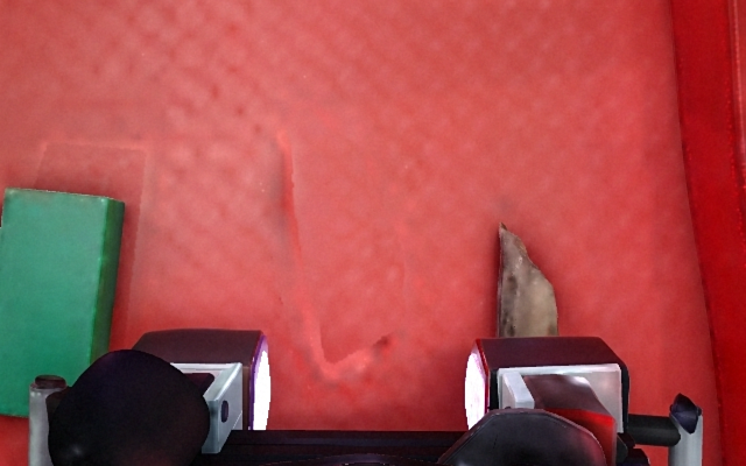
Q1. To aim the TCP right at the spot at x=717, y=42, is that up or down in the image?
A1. Up

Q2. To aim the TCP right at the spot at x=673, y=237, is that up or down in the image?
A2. Up

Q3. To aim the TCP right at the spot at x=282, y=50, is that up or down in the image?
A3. Up

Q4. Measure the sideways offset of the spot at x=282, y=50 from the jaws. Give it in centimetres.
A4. Left by 2.5 centimetres

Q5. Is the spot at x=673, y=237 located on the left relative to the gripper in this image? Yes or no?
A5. No

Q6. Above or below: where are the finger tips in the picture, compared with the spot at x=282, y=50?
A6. Below

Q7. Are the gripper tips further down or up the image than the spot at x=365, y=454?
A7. Up

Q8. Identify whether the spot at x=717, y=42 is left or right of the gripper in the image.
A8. Right

